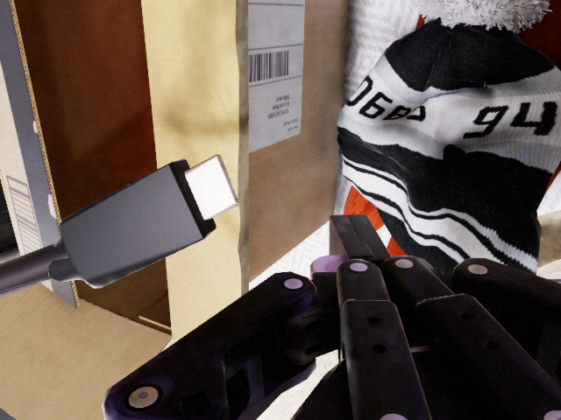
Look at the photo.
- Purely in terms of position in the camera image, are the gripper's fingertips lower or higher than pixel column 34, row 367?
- higher
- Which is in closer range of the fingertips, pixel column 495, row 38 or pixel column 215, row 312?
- pixel column 215, row 312
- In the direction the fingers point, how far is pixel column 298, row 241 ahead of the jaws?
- ~227 millimetres
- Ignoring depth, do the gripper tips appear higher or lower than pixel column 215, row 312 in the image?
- higher
